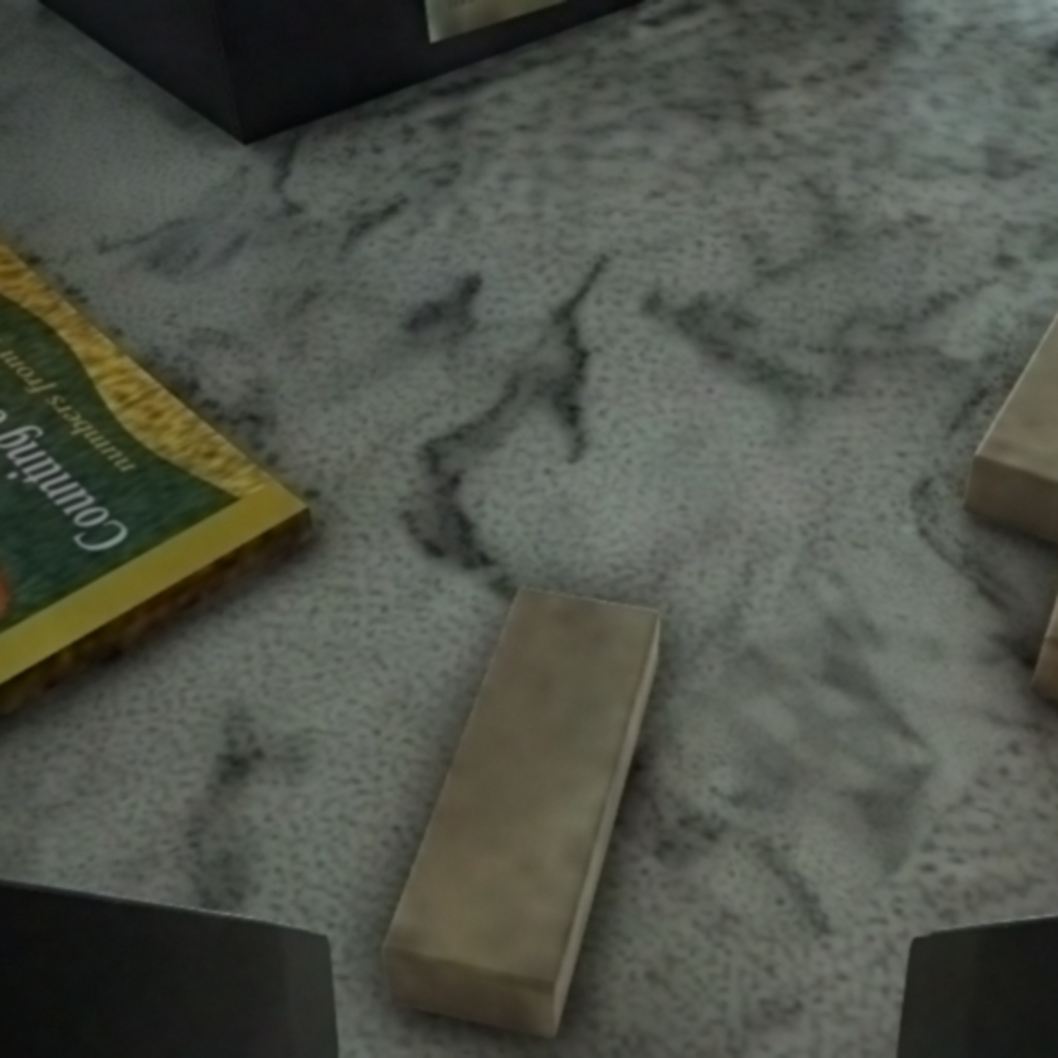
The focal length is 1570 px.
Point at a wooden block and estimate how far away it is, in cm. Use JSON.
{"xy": [562, 757], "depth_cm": 24.6}
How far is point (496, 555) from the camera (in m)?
0.302
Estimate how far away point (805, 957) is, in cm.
23.7
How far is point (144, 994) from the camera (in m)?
0.064
